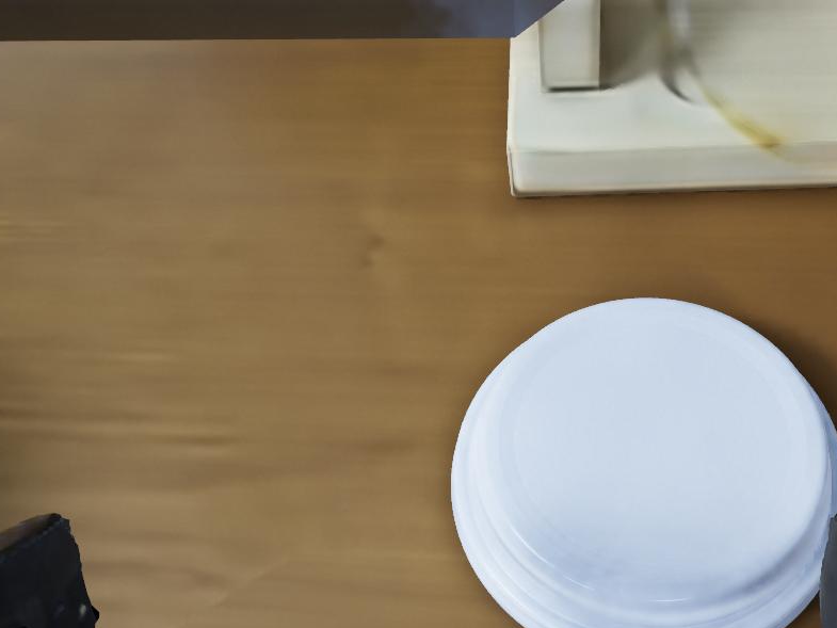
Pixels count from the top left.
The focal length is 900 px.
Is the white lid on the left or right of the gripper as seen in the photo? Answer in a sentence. In the photo, the white lid is found to the right of the gripper.
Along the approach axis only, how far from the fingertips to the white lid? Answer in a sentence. Projected onto the approach axis, the distance from the fingertips to the white lid comes to 1.9 inches.
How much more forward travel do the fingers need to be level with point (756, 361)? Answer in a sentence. To be level with point (756, 361), the gripper must still advance 2.9 inches.
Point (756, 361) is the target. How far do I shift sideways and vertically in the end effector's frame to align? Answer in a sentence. Aligning the claw with point (756, 361) in the gripper's own frame takes 2.2 inches to the right and 0.4 inches down.
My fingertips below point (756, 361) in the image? Yes.
